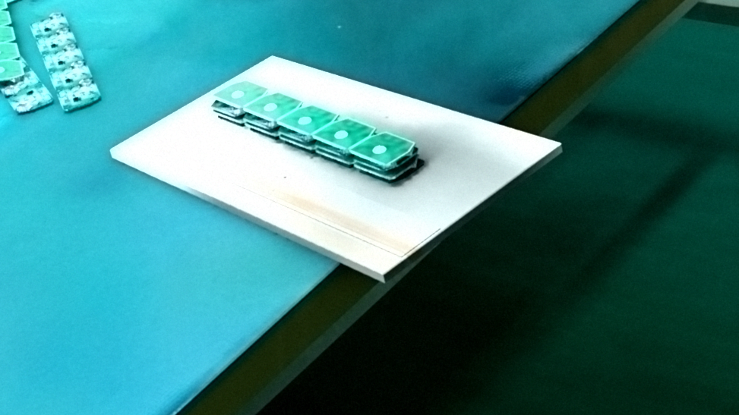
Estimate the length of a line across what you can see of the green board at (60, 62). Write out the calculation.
Real span ~ 2.5 cm
Opposite edges: (47, 69), (81, 53)
Span in the image = sqrt((81 - 47)**2 + (69 - 53)**2) = 38 px
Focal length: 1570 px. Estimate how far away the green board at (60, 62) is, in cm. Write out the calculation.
Distance from the camera = focal length * real span / span in the image = 1570 * 2.5 / 38 = 103.3 cm
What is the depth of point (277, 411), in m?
1.819
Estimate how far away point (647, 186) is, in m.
2.050
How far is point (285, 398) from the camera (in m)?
1.836
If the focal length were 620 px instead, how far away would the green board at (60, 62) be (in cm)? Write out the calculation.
Distance from the camera = focal length * real span / span in the image = 620 * 2.5 / 38 = 40.8 cm
